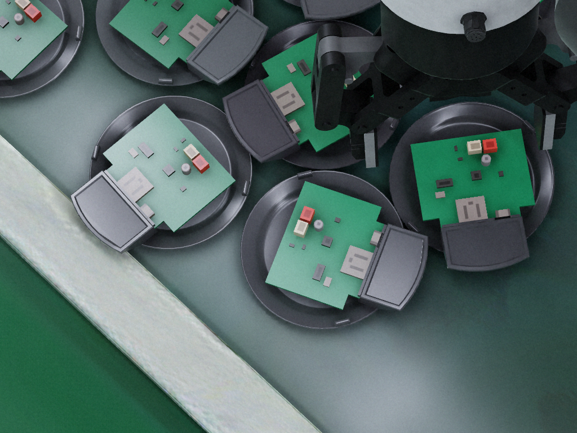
(1) Depth of the green circuit board module seen at 489,153 from the viewer? I need it in centimetres. Round it. Just the number.
Solution: 101
(2) What is the distance between the camera and point 430,297? I need it in centimetres. Round it. Just the number.
Solution: 100
(3) What is the Euclidean distance between point 430,297 and the green circuit board module seen at 489,153? I need it in centimetres. Round it. Just the number.
Solution: 8
(4) What distance is point 418,115 from the camera at? I need it in centimetres. Round it. Just the number.
Solution: 104
(5) Give me the range from the camera to point 231,273. I need it in centimetres. Round it. Just the number.
Solution: 101
(6) Could you work out the distance between point 471,158 and point 535,429? I need it in centimetres. Round it. Just the number.
Solution: 15
